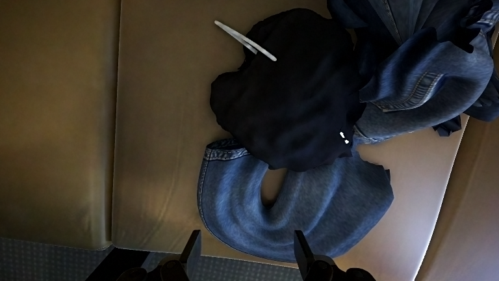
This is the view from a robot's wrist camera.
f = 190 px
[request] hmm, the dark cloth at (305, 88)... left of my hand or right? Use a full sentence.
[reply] Relative to the gripper, the dark cloth at (305, 88) is on the right.
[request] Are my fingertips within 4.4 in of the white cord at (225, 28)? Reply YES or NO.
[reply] NO
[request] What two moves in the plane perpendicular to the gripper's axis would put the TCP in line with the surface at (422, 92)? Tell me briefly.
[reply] You'd move 15.4 cm to the right and 12.5 cm up.
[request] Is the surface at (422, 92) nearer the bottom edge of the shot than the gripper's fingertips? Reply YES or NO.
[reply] NO.
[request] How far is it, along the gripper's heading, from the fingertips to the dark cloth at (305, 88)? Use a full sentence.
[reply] Ignoring sideways offset, the dark cloth at (305, 88) is ahead of the fingertips along the tool axis by 3.7 cm.
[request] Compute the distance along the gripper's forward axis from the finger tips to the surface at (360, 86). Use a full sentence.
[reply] Moving straight along its axis, the tool tip reaches the level of the surface at (360, 86) after 6.3 cm.
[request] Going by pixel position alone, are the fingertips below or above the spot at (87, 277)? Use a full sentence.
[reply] In the image, the fingertips are above the spot at (87, 277).
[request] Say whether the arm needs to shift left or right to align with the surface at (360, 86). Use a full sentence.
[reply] To center on the surface at (360, 86), the arm must translate right.
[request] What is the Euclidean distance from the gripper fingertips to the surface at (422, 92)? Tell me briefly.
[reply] The surface at (422, 92) lies roughly 19.8 cm from the fingertips.
